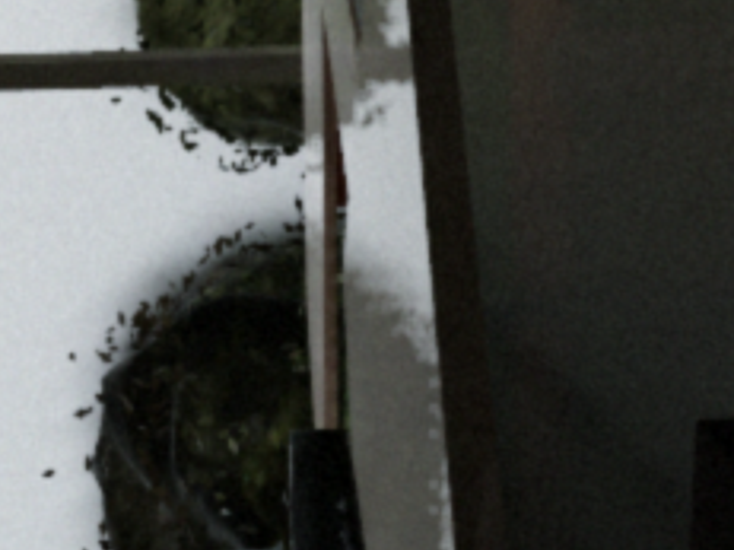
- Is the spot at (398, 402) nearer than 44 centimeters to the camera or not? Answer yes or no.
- Yes
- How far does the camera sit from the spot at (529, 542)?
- About 0.252 meters
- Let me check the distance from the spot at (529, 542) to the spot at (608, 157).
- About 0.158 meters
